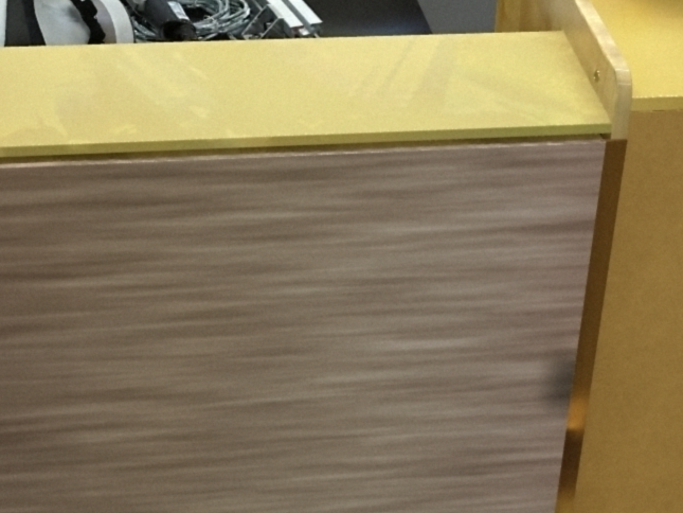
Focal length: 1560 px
What depth would a depth sensor at the camera report for the grey cable located at (x=213, y=23), in m? -> I'd say 1.82 m.
Distance between the grey cable located at (x=213, y=23) and the black cylinder located at (x=164, y=14) please
In m, please. -> About 0.06 m apart.
I need to know which is nearer the camera, pixel (x=649, y=81) or the black cylinder located at (x=164, y=14). -> It looks like pixel (x=649, y=81) is nearer.
What's the distance to pixel (x=286, y=337) from the camera position, in m? -> Depth: 1.22 m.
